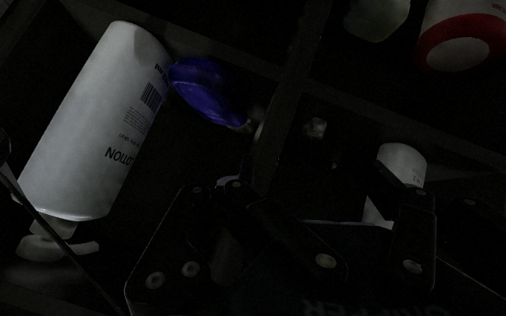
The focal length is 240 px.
1. To aim at pixel (501, 70), where should the TCP go, across and up or down? No need to be exact. Reply in plain English.
The end effector points straight at pixel (501, 70) after shifting 0.27 metres to the right and 0.05 metres up.
2. how far do I still have to push forward to be even with the white pump bottle @ (100, 120)
No need to be exact. Reply in plain English.
Along the tool axis, the white pump bottle @ (100, 120) sits beyond the tool tip by 0.04 metres.
3. what in-plane offset gets the end effector aligned with the purple container @ (188, 61) in the wrist cam view
No need to be exact. Reply in plain English.
Getting the TCP in line with the purple container @ (188, 61) takes 0.11 metres to the left and 0.06 metres up.
4. Would the gripper still be short of the purple container @ (188, 61) after advancing 0.2 metres in the direction it points?
no
